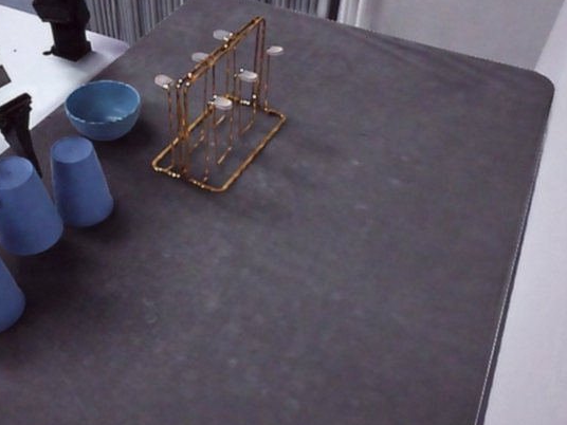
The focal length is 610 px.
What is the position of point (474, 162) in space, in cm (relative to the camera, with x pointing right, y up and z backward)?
(31.1, 8.2, -101.5)

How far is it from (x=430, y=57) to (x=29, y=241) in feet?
2.843

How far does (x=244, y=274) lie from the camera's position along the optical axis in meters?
0.810

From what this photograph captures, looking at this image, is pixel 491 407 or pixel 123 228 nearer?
pixel 491 407

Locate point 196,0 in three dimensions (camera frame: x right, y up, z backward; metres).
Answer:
(-0.196, 0.473, -1.359)

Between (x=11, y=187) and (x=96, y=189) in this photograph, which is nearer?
(x=11, y=187)

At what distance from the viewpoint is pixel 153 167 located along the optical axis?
0.944 meters

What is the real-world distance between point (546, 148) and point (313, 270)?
47.2 centimetres

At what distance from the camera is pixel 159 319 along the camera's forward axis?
74.7 centimetres

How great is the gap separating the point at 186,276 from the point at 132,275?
7.2 cm

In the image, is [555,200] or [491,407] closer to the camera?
[491,407]

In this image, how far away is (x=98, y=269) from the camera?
796 mm

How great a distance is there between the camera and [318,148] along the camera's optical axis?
1014mm

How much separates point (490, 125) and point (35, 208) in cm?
77.4

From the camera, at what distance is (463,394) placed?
70.5 cm

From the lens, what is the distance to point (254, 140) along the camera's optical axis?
1.017 m

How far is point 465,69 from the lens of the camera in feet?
4.018
